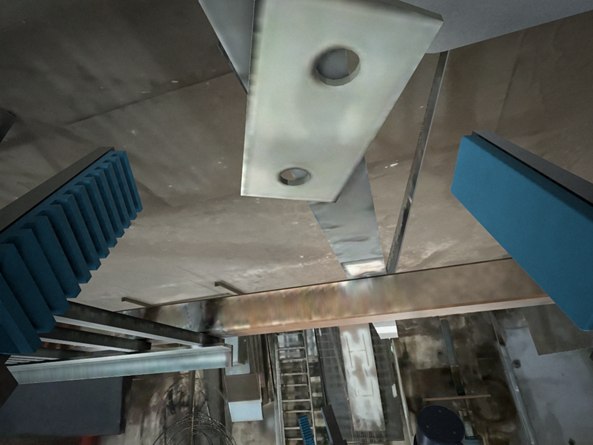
Say whether the grey steel rail at (170,356) is left of the gripper. True or false? Answer: true
What left/right and up/down correction puts the off-white metal plate at (282,102) dead ahead of the jaws, in centimetres? Round it. Don't use digits. Answer: zero centimetres left; one centimetre up
Is it point (267,21) or point (497,295) that's closer to the gripper fingers? Answer: point (267,21)
what in-plane offset gets the end effector aligned with point (199,364) in the wrist cam view
Report lengths in centimetres. Round it. Don't use digits. Answer: nine centimetres left; twenty-five centimetres down
